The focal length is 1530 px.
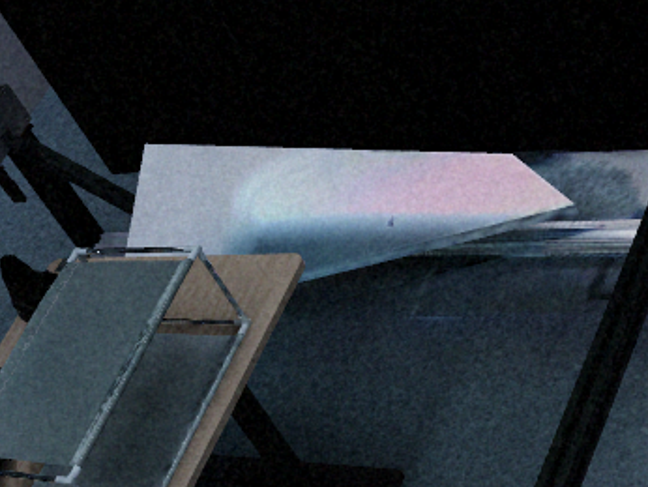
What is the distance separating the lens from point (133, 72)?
154.25 inches

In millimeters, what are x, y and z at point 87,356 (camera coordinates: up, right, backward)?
(-178, -373, -2384)

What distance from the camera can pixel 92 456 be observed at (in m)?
2.501

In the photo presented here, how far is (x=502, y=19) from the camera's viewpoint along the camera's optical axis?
10.717ft

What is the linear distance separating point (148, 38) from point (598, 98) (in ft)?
3.742

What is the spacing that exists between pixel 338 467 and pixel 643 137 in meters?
0.989

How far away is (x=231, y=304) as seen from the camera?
2.537 metres

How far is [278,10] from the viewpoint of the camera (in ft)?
11.524

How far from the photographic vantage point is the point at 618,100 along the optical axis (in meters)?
3.323

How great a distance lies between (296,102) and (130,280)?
137.0 cm

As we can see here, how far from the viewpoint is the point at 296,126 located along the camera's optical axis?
3.823m

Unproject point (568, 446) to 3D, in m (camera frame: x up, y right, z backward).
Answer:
(-0.244, 0.291, -1.851)

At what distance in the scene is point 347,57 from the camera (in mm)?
3590

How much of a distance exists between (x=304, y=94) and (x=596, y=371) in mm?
1933

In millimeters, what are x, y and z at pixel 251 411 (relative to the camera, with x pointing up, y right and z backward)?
(-327, -140, -2970)

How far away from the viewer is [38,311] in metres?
2.513
